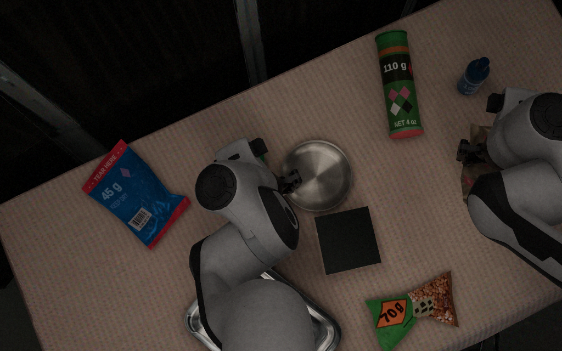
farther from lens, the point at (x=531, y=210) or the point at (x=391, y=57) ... The point at (x=391, y=57).
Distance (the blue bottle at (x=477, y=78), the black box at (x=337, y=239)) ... 0.40 m.
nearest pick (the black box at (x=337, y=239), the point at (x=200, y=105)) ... The black box at (x=337, y=239).
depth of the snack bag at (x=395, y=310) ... 1.30 m.
